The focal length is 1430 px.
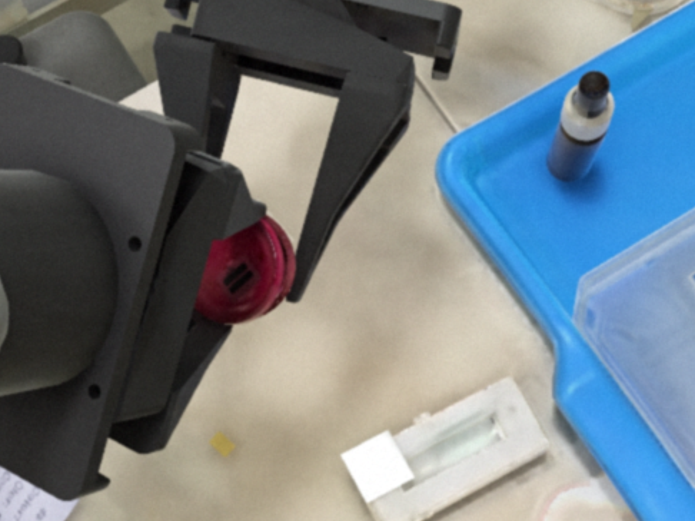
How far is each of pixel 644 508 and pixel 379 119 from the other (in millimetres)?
214

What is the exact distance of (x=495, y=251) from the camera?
0.61 metres

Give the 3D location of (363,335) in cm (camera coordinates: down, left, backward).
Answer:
(3.2, -0.7, -61.6)

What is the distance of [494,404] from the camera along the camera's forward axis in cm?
59.3

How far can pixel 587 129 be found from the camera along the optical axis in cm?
57.9

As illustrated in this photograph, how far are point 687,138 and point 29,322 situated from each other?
396mm

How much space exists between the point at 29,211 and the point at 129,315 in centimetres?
3.9

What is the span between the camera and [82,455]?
0.36 meters

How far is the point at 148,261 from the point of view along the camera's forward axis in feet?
1.17

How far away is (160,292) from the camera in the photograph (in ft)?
1.22

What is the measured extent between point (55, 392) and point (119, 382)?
0.02m

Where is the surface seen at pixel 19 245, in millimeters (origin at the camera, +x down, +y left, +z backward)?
(-3, 76, -326)

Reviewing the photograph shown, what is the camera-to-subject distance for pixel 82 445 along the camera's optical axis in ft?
1.20

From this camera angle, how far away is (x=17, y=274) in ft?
1.06

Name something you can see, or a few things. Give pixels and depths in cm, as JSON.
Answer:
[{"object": "cover slip", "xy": [372, 474], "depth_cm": 58.1}]
